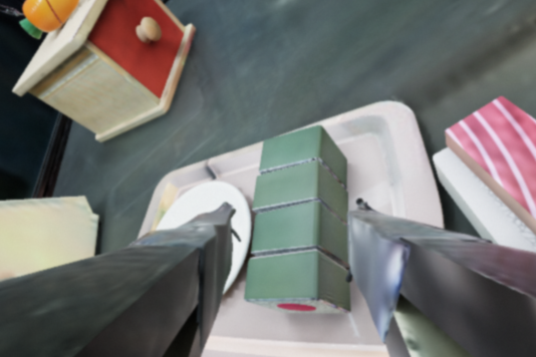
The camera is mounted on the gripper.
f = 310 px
Determine the lateral and vertical displacement of the end effector required to align it with the orange carrot @ (35, 24) in the gripper's own frame. Roughly is fine.
Left by 25 cm, up by 7 cm.
Would you say the wooden box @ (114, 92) is left or right of the gripper?
Left.
how far till the fingertips are even with the surface at (422, 96)
Roughly is fine.
11 cm.
How far left or right of the fingertips is the surface at (422, 96)? Roughly is fine.
Right by 8 cm.
